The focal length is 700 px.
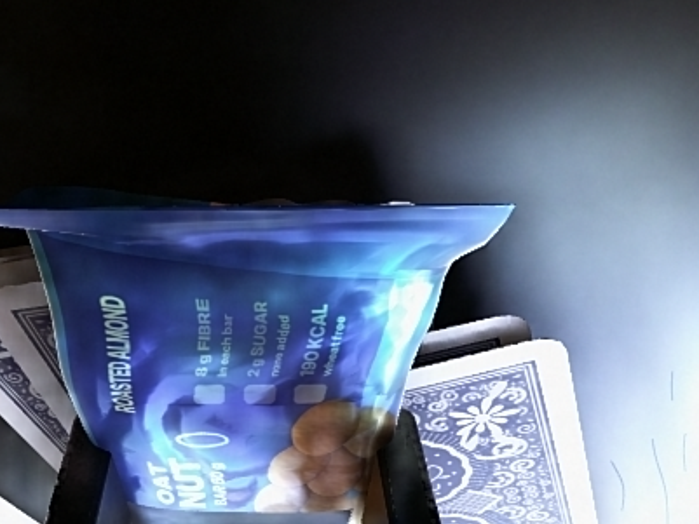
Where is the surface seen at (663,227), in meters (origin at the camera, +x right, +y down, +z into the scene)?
(0.043, -0.005, 0.106)

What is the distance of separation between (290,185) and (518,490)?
0.07 m

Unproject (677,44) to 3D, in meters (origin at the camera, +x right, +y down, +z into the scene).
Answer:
(0.036, -0.024, 0.086)

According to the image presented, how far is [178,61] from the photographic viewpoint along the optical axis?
81mm

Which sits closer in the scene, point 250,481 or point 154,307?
point 154,307

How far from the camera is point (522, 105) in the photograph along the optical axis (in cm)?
9.0

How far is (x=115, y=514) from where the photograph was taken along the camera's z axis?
9.6cm

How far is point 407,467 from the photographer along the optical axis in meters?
0.10

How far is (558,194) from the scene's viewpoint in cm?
10.0

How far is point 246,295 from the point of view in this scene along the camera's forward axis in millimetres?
74

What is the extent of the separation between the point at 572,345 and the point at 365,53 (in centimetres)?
6.6

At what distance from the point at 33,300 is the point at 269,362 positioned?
0.122ft

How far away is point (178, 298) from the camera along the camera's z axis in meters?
0.07

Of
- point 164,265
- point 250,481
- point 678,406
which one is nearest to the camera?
point 164,265

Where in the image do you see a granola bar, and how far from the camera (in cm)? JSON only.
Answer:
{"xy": [222, 324], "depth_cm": 7.6}

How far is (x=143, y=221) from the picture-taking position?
0.07 metres

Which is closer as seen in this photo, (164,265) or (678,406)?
(164,265)

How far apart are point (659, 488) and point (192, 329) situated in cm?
12.6
